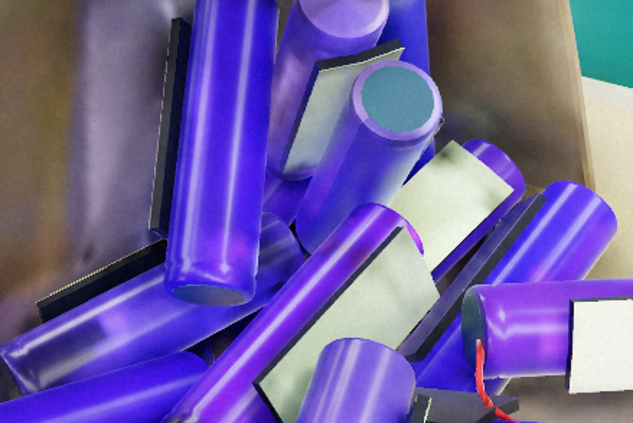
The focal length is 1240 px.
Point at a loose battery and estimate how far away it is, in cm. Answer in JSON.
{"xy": [217, 132], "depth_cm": 25.4}
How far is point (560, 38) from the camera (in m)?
0.265
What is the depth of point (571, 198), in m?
0.274
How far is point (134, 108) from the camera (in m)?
0.273
